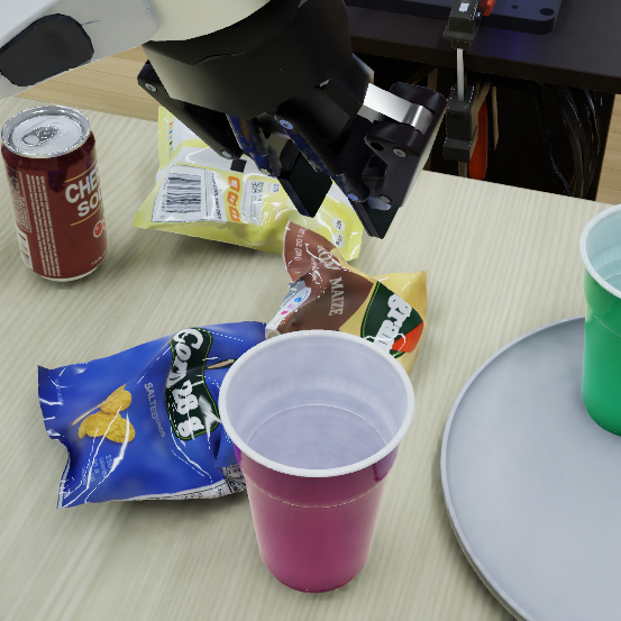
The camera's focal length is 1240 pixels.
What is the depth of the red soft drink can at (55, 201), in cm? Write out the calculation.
Actual size ~ 11.3 cm
Opposite edges: (42, 105), (67, 280)
Apparent size = sqrt((67 - 42)**2 + (280 - 105)**2) = 177 px
Depth = focal length * actual size / apparent size = 1240 * 11.3 / 177 = 79.2 cm
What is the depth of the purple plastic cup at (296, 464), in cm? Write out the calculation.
Actual size ~ 12.8 cm
Opposite edges: (265, 565), (339, 331)
Apparent size = sqrt((339 - 265)**2 + (565 - 331)**2) = 245 px
Depth = focal length * actual size / apparent size = 1240 * 12.8 / 245 = 64.8 cm
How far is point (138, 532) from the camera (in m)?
0.667
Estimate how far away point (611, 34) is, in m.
0.968
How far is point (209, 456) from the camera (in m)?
0.677
